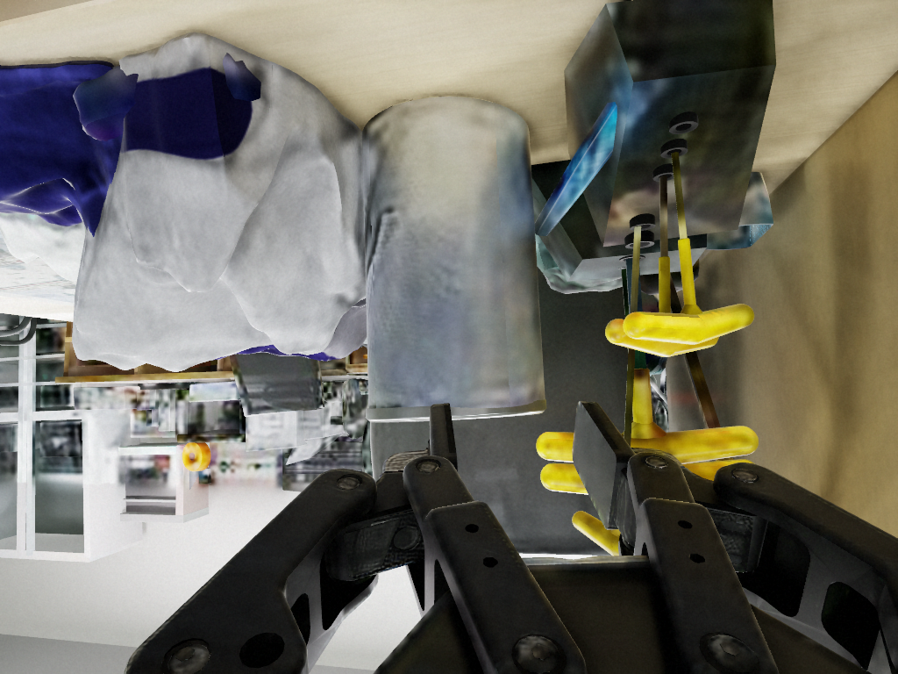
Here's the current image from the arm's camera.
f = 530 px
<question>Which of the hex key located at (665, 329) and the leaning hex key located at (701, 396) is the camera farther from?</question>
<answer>leaning hex key</answer>
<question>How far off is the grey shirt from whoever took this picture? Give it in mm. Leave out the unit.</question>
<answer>208</answer>
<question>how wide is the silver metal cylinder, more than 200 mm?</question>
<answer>no</answer>
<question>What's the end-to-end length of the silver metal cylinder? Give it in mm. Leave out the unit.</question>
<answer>153</answer>
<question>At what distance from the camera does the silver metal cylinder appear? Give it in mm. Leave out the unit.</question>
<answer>243</answer>
